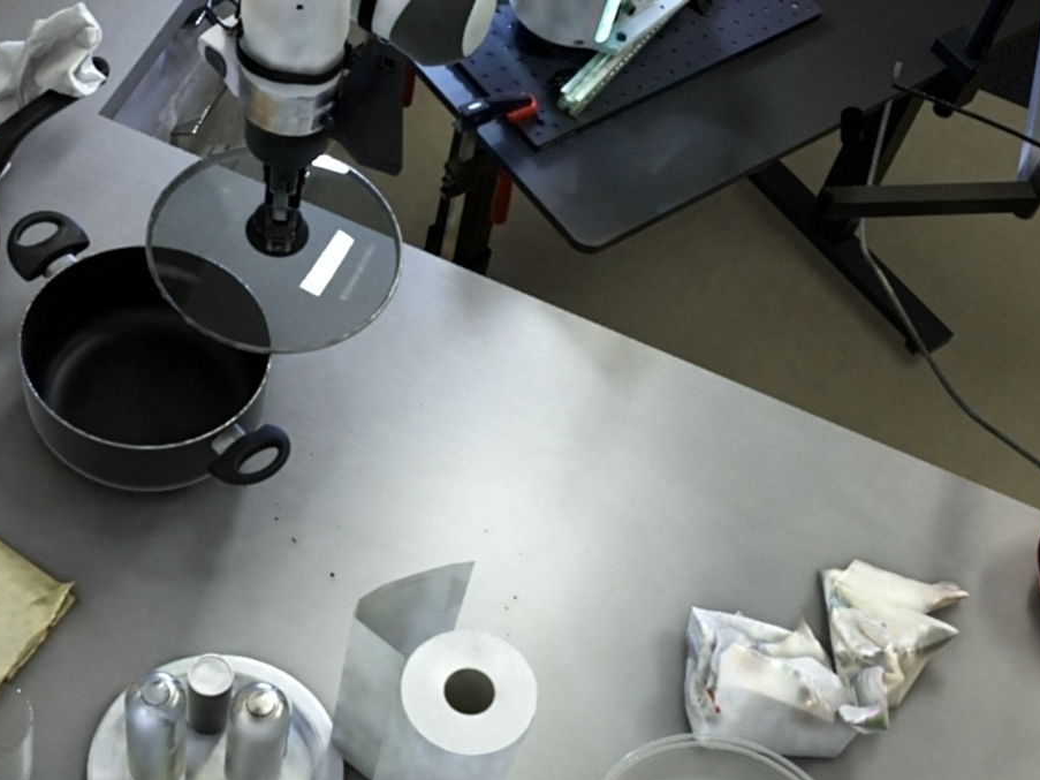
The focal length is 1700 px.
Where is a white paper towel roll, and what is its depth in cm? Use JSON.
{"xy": [388, 720], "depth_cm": 146.1}
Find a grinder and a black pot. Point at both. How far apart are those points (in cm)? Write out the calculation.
Grinder: at (248, 778), depth: about 145.3 cm
Black pot: at (80, 330), depth: about 177.6 cm
Gap in the image plane: about 47.7 cm
Depth gap = 177.6 - 145.3 = 32.3 cm
Straight-line distance = sqrt(gap in the image plane^2 + depth gap^2) = sqrt(47.7^2 + 32.3^2) = 57.6 cm
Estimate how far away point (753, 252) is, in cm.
323.2
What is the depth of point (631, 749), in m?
1.65
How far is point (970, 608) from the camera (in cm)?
179.6
